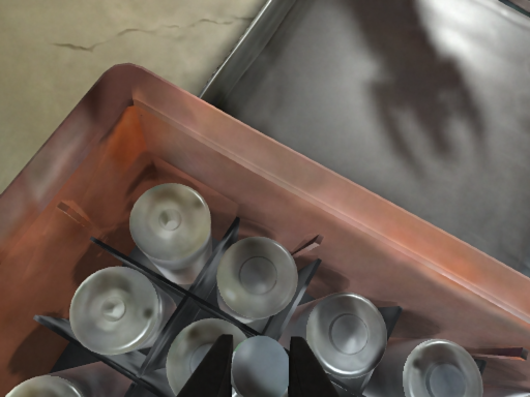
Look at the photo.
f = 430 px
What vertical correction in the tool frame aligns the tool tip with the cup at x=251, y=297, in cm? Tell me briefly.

Shift 2.9 centimeters down.

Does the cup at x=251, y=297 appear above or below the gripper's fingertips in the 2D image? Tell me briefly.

The cup at x=251, y=297 appears above the gripper's fingertips in the 2D image.

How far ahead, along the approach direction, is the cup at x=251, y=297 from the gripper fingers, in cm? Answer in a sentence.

Along the gripper's pointing direction, the cup at x=251, y=297 lies ahead of the fingertips by 5.9 centimeters.

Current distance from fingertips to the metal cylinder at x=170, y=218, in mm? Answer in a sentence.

The distance separating the metal cylinder at x=170, y=218 from the fingertips is 97 millimeters.

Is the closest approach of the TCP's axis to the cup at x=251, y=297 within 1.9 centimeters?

nope

